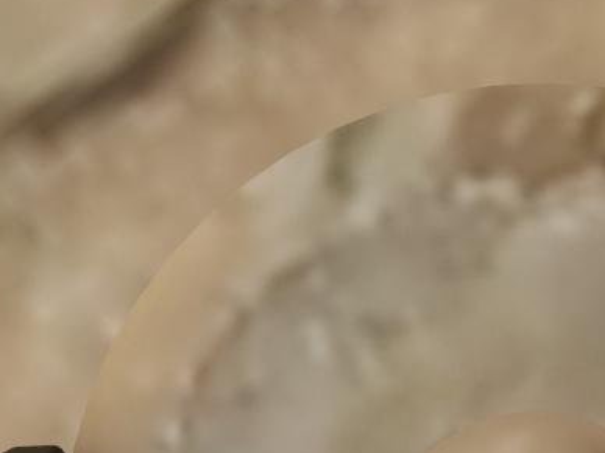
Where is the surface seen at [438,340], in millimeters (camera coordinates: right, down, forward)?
(11, 9, 110)

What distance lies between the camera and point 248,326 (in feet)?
0.364

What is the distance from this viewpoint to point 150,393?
111 mm

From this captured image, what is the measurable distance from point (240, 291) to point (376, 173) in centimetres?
1.4

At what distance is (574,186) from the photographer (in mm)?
110

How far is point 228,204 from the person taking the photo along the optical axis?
0.365ft

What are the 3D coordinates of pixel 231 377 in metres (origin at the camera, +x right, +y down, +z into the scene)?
(-0.006, 0.012, 0.111)

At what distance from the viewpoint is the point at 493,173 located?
11.0 cm

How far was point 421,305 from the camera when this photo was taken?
4.34 inches

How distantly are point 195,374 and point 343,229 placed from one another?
0.66 inches

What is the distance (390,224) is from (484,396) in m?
0.016

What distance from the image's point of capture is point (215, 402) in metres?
0.111

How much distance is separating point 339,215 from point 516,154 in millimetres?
15

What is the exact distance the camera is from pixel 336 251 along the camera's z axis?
0.111 m

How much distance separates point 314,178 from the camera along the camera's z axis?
4.36 inches

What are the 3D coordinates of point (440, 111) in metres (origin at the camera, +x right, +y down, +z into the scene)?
(0.011, -0.009, 0.110)
